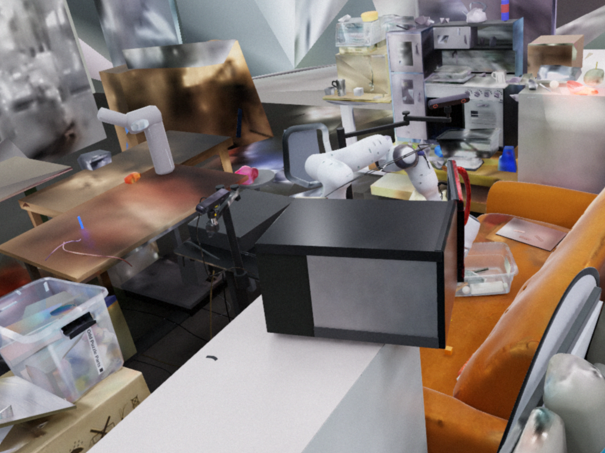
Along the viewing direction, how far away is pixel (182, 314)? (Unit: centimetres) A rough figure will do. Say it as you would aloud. three hundred seventy-three centimetres
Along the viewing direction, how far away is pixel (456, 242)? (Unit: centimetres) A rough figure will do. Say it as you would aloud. one hundred sixty-eight centimetres
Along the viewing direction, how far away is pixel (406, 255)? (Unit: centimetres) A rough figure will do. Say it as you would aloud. one hundred forty-one centimetres
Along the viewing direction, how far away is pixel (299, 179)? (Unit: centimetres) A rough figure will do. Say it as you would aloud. three hundred fifty-seven centimetres
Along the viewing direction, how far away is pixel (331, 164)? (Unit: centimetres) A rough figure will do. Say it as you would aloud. two hundred thirty-six centimetres
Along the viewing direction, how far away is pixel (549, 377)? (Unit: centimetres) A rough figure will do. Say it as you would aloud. one hundred fifty-two centimetres
